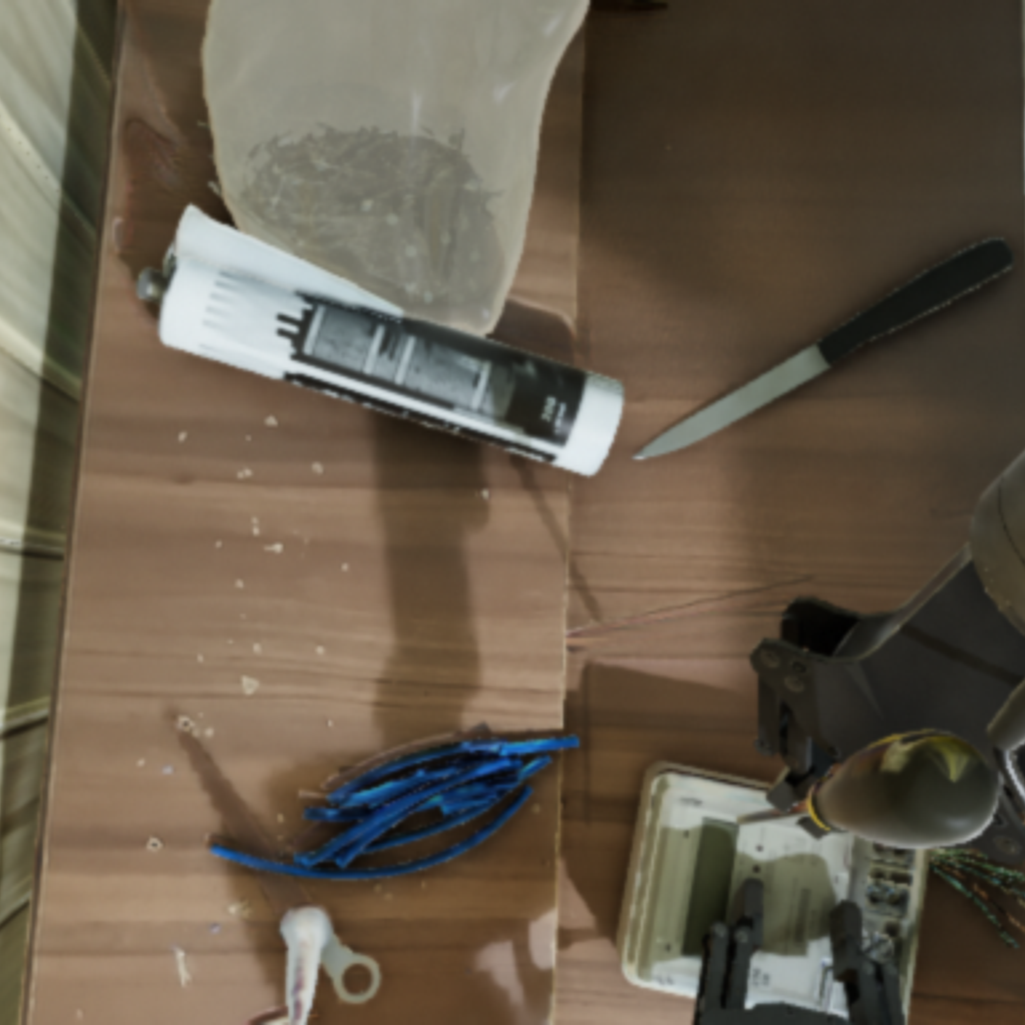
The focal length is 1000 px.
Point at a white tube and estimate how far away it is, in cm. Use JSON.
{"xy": [206, 230], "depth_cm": 45.6}
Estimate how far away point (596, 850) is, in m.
0.523
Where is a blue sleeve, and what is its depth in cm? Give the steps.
Position in the image: (364, 799)
Opposite edges: (339, 804), (461, 763)
Apparent size = √((461 - 339)² + (804 - 763)²) = 129 px
True size ≈ 6.3 cm
Depth = focal length × true size / apparent size = 1000 × 6.3 / 129 = 48.8 cm
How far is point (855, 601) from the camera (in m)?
0.532
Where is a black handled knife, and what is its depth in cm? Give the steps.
Position in the image: (876, 321)
Opposite edges: (638, 452), (1008, 247)
Apparent size = √((1008 - 638)² + (452 - 247)²) = 423 px
True size ≈ 22.5 cm
Depth = focal length × true size / apparent size = 1000 × 22.5 / 423 = 53.2 cm
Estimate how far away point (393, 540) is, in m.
0.515
